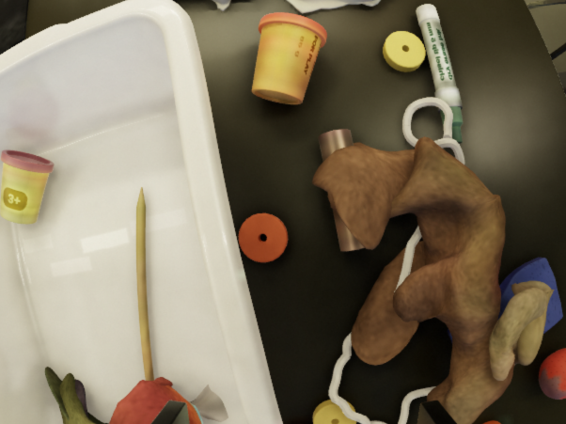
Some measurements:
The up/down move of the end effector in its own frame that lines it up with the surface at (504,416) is 0.12 metres down.
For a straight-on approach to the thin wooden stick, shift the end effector 0.12 metres to the left and 0.01 metres up.
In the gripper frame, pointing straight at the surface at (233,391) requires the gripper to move down.
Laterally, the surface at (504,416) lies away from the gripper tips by 0.19 metres to the right.
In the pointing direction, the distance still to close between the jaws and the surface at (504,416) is 0.13 metres.
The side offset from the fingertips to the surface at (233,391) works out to 0.05 metres to the left.
